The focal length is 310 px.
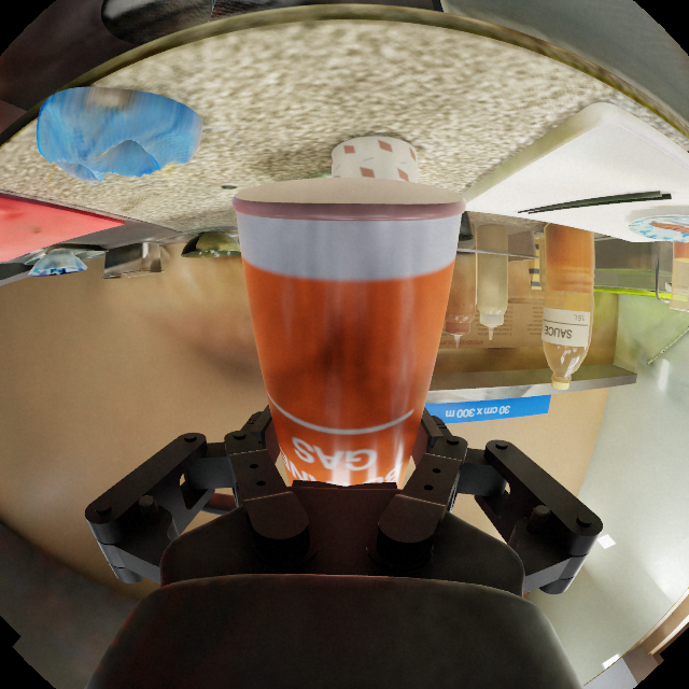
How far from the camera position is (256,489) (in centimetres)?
7.0

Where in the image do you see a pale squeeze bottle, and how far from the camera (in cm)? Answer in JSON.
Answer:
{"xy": [491, 268], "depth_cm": 54.1}

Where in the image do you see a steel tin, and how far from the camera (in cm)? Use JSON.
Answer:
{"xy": [146, 262], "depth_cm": 60.9}

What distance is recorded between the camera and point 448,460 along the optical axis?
0.280ft

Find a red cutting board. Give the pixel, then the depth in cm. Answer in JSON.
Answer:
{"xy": [17, 233], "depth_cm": 24.9}

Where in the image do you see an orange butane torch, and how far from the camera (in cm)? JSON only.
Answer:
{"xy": [311, 300], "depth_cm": 6.7}

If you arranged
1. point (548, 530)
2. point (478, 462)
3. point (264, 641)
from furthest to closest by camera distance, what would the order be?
point (478, 462) → point (548, 530) → point (264, 641)

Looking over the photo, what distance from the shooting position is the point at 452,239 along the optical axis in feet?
0.227

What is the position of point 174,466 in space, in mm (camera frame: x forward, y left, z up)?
(83, 54, -39)

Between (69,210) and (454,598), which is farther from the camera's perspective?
(69,210)

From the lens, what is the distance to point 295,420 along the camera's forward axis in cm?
9.6

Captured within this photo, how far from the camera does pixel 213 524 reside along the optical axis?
0.062 metres

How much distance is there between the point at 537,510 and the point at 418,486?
3.5 centimetres

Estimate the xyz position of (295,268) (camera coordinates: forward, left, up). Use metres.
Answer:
(0.064, 0.010, 0.016)

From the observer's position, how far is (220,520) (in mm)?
64

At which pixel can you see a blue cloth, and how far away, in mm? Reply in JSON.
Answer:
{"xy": [74, 134], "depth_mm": 98}

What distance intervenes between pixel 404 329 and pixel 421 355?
0.014 metres

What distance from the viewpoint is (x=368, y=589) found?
0.024 meters

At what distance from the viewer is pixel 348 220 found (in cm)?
5.5

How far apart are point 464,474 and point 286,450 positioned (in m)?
0.068

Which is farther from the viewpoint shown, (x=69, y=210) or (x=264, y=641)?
(x=69, y=210)

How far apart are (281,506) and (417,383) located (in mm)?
52

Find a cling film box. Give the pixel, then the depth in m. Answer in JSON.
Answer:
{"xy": [529, 404], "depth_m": 0.656}
